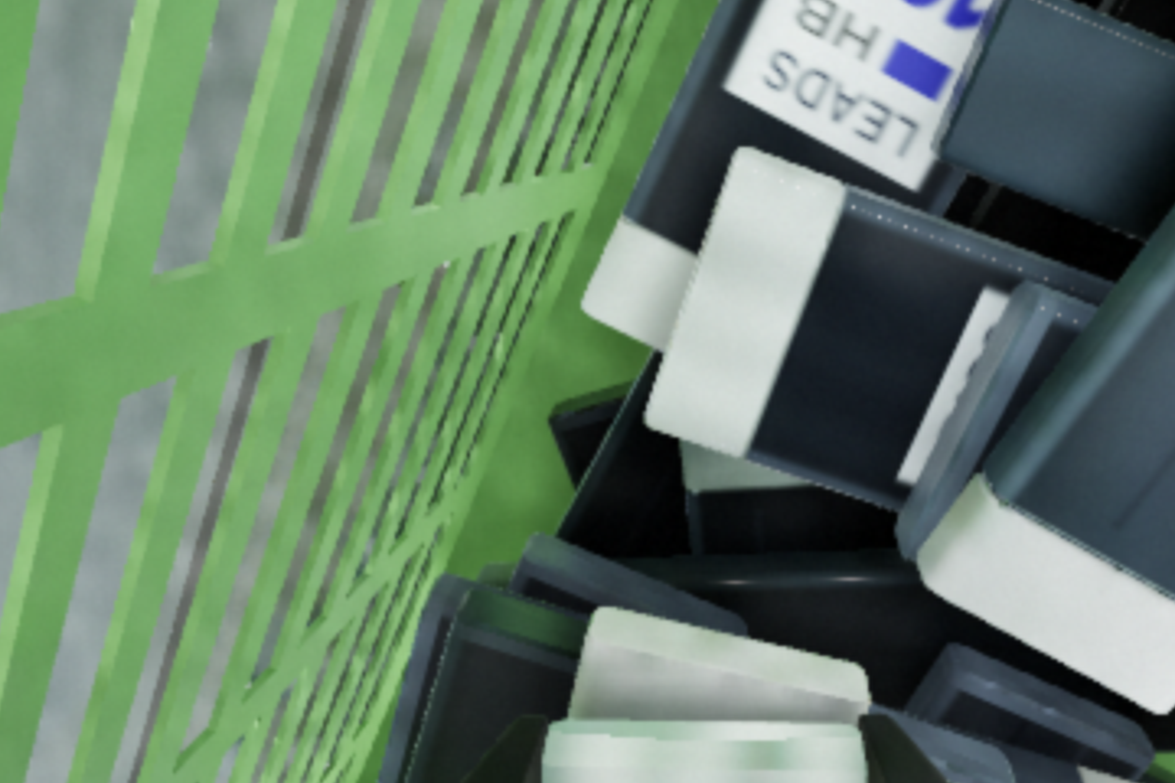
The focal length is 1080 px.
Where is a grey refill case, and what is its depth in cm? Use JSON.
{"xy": [1049, 314], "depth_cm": 10.6}
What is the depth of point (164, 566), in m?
0.073
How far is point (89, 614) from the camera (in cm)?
19.4
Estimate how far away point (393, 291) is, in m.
0.168
